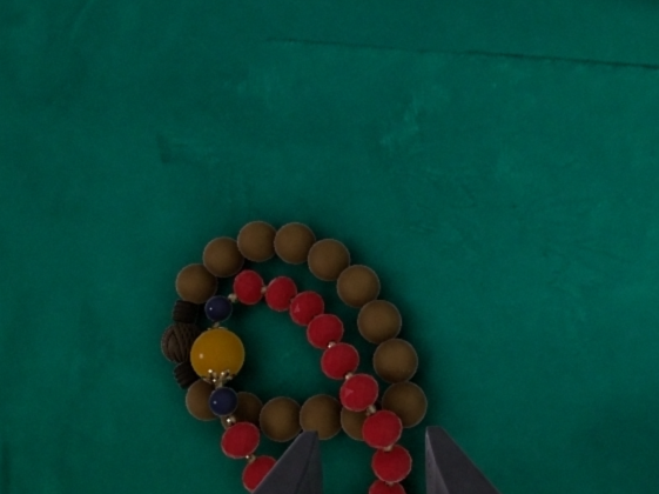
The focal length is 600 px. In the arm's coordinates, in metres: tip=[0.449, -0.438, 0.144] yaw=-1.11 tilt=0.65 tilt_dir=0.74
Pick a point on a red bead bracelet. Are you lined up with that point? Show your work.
Red bead bracelet: pixel (384, 493)
Where the gripper would land if lowered straight down: (412, 430)
Gap right in the image ≈ -0.007 m
Gap up in the image ≈ -0.014 m
Image right, in the arm's axes = (cos(yaw), sin(yaw)) = (cos(-1.11), sin(-1.11)) = (0.445, -0.896)
Image up, in the arm's axes = (-sin(yaw), cos(yaw)) = (0.896, 0.445)
Move = gap right * image right + gap up * image up = -0.007 * (0.445, -0.896) + (-0.014) * (0.896, 0.445) = (-0.016, 0.000) m
Target = tip + move = (0.449, -0.438) + (-0.016, 0.000) = (0.433, -0.438) m
Length of the move = sqrt((-0.016)^2 + 0.000^2) = 0.016 m
Lined up (within 0.02 m)? 0.016 < 0.02, so yes
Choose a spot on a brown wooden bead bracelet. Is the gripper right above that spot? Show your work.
Brown wooden bead bracelet: pixel (251, 239)
Where the gripper would land if lowered straight down: (412, 430)
Gap right in the image ≈ -0.043 m
Gap up in the image ≈ 0.055 m
Image right, in the arm's axes = (cos(yaw), sin(yaw)) = (cos(-1.11), sin(-1.11)) = (0.445, -0.896)
Image up, in the arm's axes = (-sin(yaw), cos(yaw)) = (0.896, 0.445)
Move = gap right * image right + gap up * image up = -0.043 * (0.445, -0.896) + 0.055 * (0.896, 0.445) = (0.030, 0.063) m
Target = tip + move = (0.449, -0.438) + (0.030, 0.063) = (0.479, -0.375) m
Length of the move = sqrt(0.030^2 + 0.063^2) = 0.070 m
Lined up (within 0.02 m)? 0.070 >= 0.02, so no
